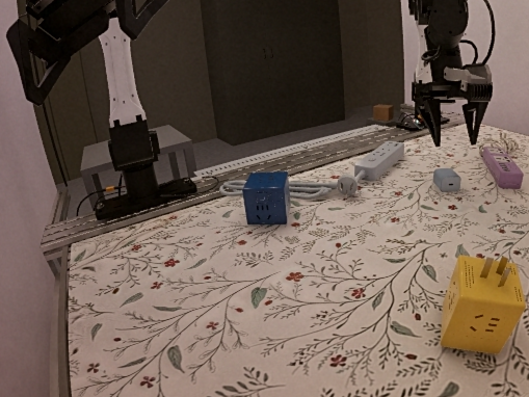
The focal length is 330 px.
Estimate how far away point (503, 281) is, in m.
0.217
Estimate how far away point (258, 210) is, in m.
0.469
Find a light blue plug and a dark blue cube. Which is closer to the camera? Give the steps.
Light blue plug: pixel (451, 183), depth ~ 50.8 cm
Dark blue cube: pixel (264, 191), depth ~ 45.5 cm
Depths: 45.5 < 50.8
Closer to the camera: dark blue cube
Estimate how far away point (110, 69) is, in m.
0.488
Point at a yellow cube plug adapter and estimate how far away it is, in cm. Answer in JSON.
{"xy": [477, 295], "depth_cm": 21.6}
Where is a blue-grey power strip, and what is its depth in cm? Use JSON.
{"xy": [369, 169], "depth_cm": 57.4}
